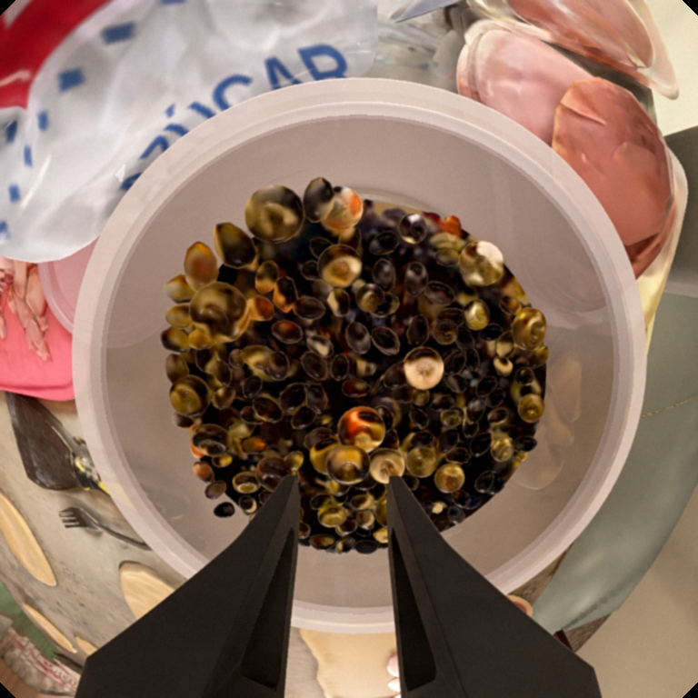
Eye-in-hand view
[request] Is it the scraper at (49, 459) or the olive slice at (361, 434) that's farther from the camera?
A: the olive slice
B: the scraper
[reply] B
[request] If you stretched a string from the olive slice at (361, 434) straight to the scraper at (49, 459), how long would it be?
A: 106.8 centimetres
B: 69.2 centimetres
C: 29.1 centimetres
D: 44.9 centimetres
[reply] C
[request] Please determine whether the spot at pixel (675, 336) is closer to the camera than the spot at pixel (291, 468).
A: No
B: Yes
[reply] A
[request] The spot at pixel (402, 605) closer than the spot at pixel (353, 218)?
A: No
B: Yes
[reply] B
